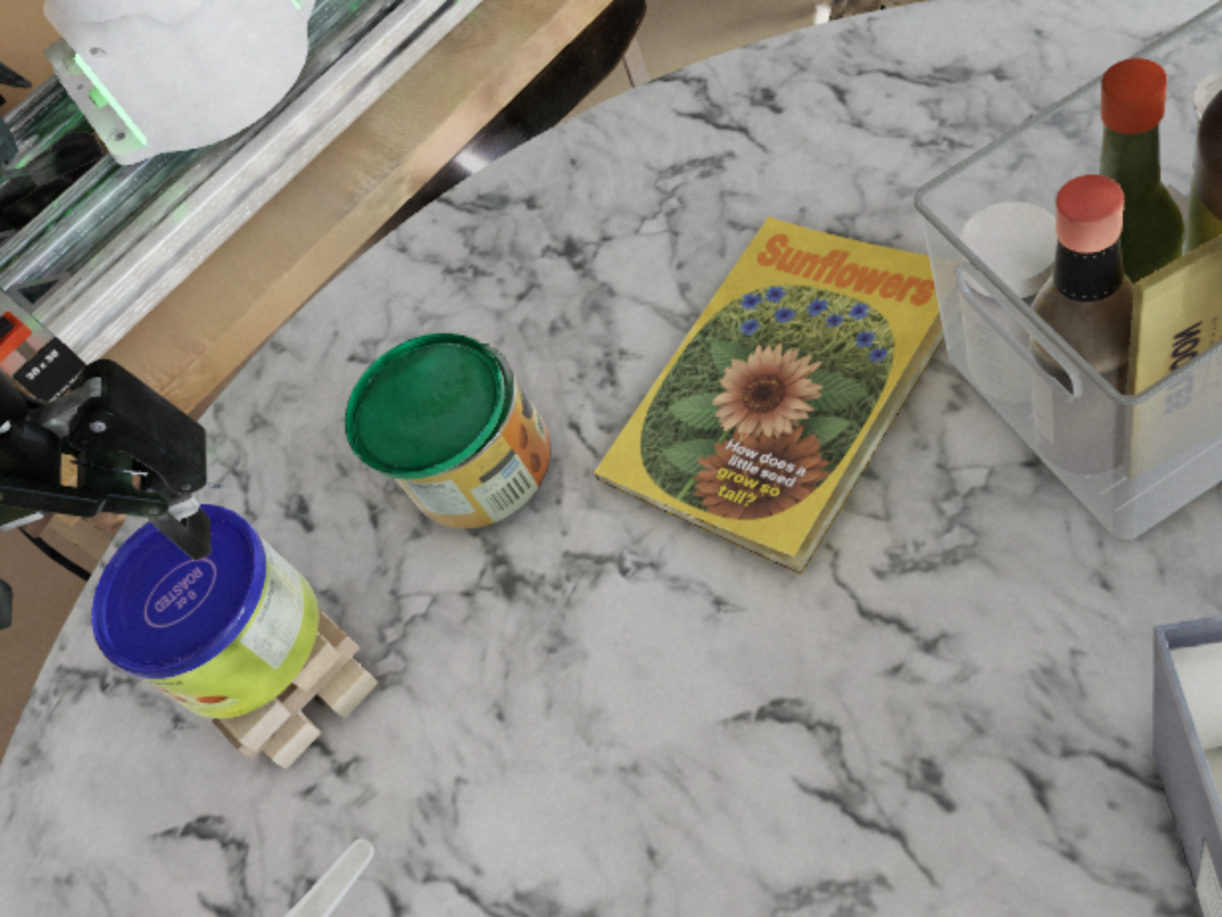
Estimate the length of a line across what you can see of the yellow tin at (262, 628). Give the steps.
Real span ≈ 8.1 cm
Endpoints: (190, 712), (305, 578)
Apparent span = √((305 - 190)² + (712 - 578)²) = 177 px
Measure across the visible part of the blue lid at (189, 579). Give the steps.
Real span ≈ 8.6 cm
Endpoints: (109, 660), (247, 522)
Apparent span = √((247 - 109)² + (660 - 522)²) = 195 px
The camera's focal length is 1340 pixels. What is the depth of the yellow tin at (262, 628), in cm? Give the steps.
Distance = focal length · real span / apparent span = 1340 · 8.1 / 177 = 61.3 cm
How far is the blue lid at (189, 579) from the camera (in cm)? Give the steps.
Distance = focal length · real span / apparent span = 1340 · 8.6 / 195 = 59.1 cm
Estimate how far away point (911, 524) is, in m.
0.66
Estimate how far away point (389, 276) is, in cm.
84.7
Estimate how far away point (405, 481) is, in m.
0.69
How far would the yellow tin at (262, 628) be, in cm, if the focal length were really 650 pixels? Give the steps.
Distance = focal length · real span / apparent span = 650 · 8.1 / 177 = 29.7 cm
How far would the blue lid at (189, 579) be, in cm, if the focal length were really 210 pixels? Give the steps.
Distance = focal length · real span / apparent span = 210 · 8.6 / 195 = 9.3 cm
